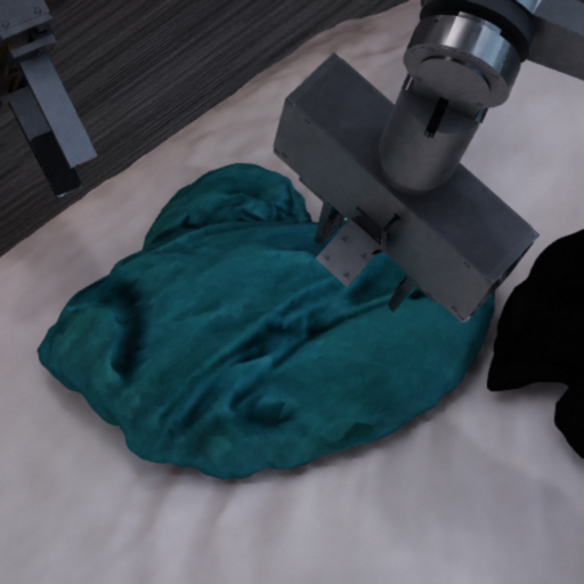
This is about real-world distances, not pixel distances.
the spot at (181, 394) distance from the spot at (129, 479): 0.1 meters
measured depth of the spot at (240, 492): 1.3 meters
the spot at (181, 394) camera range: 1.3 meters
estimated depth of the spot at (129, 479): 1.3 meters
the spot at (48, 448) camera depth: 1.4 meters
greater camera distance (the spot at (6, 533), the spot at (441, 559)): the spot at (6, 533)
